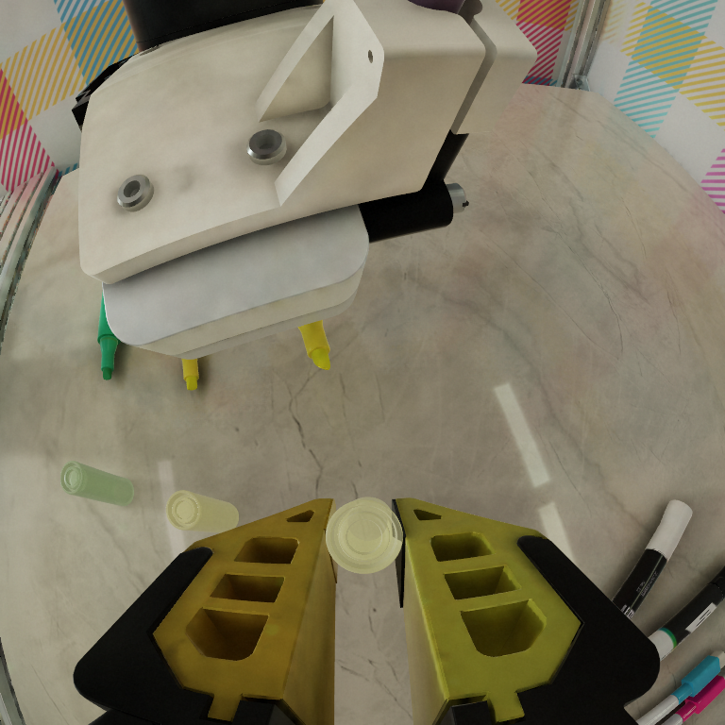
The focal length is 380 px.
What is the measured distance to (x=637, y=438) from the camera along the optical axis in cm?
16.4

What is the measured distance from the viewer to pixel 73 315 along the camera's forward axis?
0.680ft

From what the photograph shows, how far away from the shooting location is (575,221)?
23.4 cm

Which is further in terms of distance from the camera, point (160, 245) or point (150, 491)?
point (150, 491)

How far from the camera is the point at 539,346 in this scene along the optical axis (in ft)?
0.62

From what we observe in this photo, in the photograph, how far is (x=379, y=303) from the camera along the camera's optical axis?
7.97 inches

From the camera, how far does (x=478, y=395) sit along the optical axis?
0.18m

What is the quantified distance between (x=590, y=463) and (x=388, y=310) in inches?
5.25

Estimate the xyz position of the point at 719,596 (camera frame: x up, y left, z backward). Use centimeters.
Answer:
(-12.4, -18.9, -10.6)

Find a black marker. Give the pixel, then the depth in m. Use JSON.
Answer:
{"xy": [645, 566], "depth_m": 0.125}

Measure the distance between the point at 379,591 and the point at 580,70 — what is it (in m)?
0.65

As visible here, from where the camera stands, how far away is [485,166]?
0.851 feet

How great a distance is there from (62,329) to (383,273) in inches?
8.69

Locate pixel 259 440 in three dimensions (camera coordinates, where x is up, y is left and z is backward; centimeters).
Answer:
(-3.7, 4.9, -17.1)

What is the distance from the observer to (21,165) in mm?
291

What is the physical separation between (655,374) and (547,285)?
8.8cm

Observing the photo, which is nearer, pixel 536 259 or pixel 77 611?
pixel 77 611

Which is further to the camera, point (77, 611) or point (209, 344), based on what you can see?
point (77, 611)

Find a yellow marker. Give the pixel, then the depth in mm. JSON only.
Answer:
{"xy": [321, 358], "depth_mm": 124}
